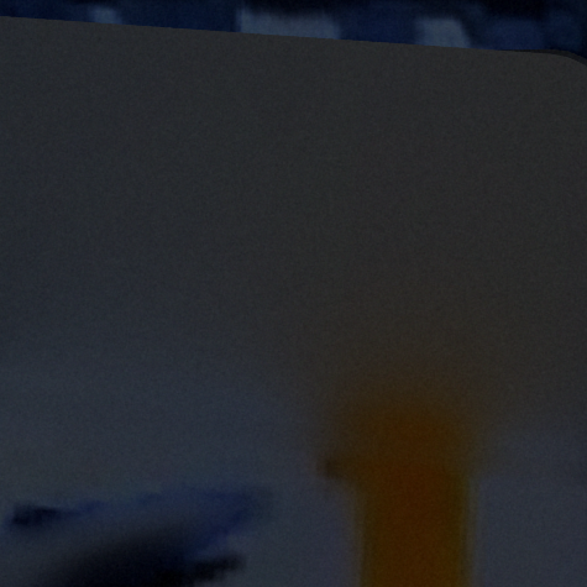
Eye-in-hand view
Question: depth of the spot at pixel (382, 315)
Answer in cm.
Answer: 12.2 centimetres

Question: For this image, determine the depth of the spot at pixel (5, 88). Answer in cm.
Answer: 12.3 centimetres

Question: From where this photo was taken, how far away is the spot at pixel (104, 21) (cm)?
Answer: 13.6 centimetres

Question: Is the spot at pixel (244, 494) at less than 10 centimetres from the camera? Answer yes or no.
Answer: No

